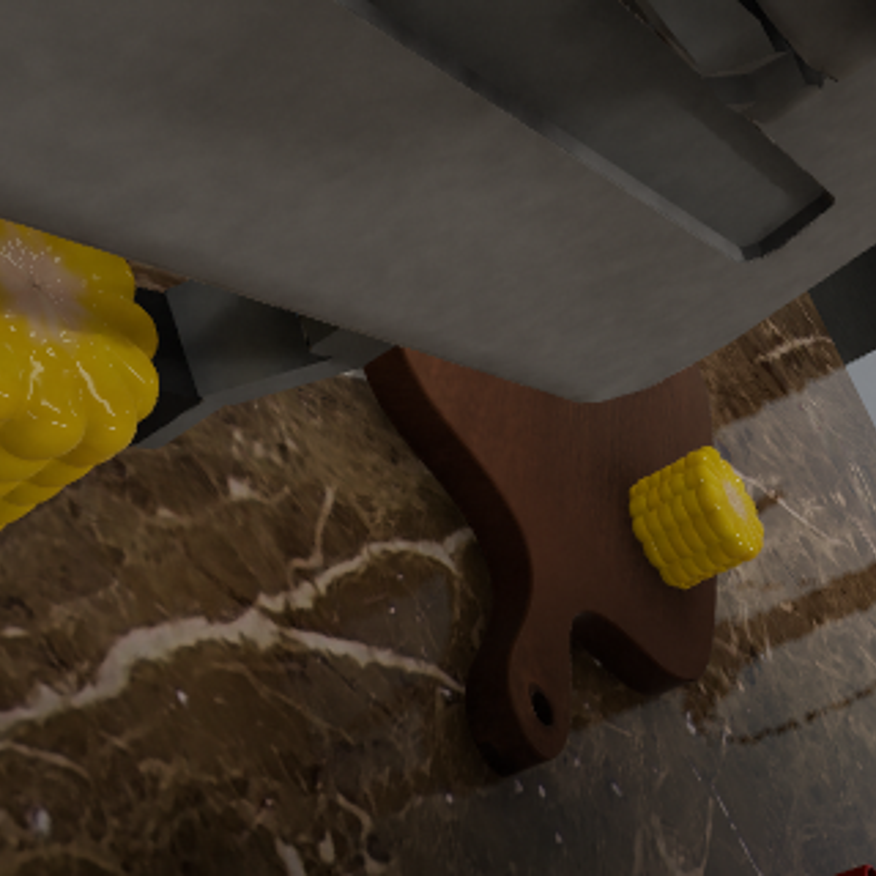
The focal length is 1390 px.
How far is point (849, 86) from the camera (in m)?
0.159
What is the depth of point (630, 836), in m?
0.448
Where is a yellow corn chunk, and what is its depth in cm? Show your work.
Position in the image: (718, 521)
Edge pixels: (667, 465), (721, 571)
Span in the image = sqrt((721 - 667)^2 + (571 - 465)^2) = 119 px
Actual span ≈ 4.4 cm
Distance = focal length * actual span / span in the image = 1390 * 4.4 / 119 = 51.4 cm
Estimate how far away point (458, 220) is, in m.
0.156
